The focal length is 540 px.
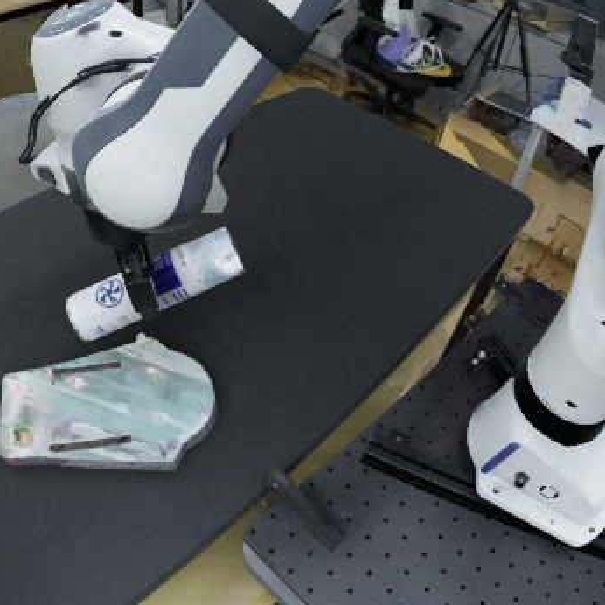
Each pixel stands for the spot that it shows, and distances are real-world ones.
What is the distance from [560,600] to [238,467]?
0.42 metres

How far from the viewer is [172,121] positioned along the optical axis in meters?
0.29

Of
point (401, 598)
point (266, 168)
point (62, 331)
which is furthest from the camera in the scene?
point (266, 168)

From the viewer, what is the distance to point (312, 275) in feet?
2.83

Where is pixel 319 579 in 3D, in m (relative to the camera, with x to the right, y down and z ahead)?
(0.018, 0.297, 0.524)

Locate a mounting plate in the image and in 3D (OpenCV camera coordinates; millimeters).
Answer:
(159, 394), at (-177, 117, 652)

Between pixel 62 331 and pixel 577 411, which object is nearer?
pixel 577 411

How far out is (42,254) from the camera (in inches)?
32.01

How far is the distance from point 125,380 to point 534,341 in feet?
1.98

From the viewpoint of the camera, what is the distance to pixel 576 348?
440mm

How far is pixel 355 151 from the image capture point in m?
1.15

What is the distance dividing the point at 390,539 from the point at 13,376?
506 millimetres

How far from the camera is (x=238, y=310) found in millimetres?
793

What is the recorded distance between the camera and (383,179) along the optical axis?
1085mm

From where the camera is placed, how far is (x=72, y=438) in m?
0.59

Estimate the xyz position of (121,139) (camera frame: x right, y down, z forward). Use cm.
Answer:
(-10.9, -9.7, 30.0)

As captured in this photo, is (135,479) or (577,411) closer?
(577,411)

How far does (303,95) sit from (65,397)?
39.33 inches

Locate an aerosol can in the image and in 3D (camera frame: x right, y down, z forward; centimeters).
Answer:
[84,312], at (-25.0, 1.5, 58.6)
